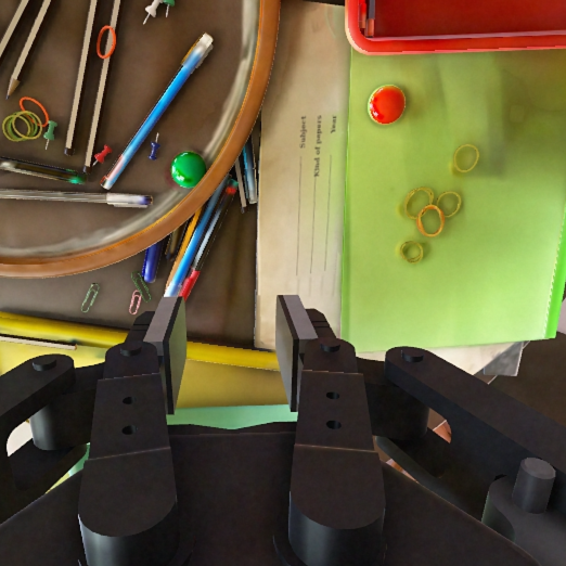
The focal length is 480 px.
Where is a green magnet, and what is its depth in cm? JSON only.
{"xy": [190, 171], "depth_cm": 40.3}
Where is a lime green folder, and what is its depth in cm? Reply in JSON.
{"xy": [536, 184], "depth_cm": 42.9}
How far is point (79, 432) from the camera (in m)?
0.111
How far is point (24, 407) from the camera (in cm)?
9.5
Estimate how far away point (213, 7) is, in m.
0.369
